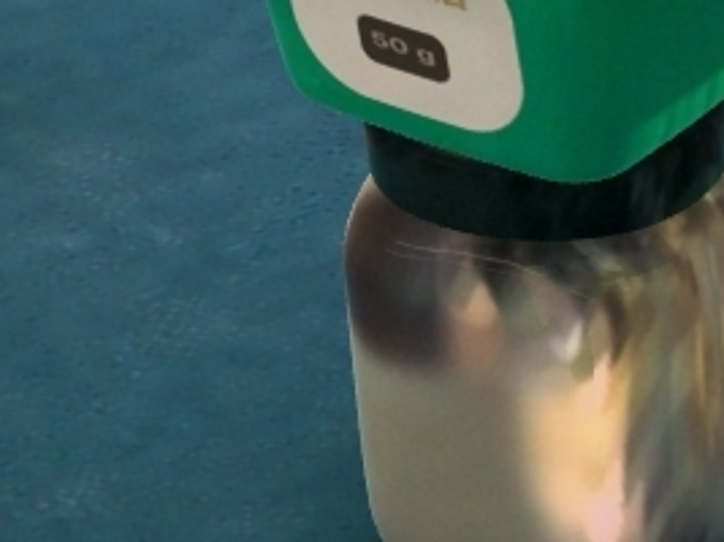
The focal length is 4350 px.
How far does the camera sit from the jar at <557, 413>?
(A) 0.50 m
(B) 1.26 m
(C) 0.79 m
(C) 0.79 m
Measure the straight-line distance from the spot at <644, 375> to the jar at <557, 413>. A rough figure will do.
0.02 m
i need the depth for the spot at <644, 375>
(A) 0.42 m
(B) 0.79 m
(B) 0.79 m
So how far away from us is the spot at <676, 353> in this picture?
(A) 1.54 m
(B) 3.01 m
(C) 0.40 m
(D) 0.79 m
(D) 0.79 m
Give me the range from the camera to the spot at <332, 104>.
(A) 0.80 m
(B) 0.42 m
(A) 0.80 m
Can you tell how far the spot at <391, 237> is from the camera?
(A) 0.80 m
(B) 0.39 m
(A) 0.80 m
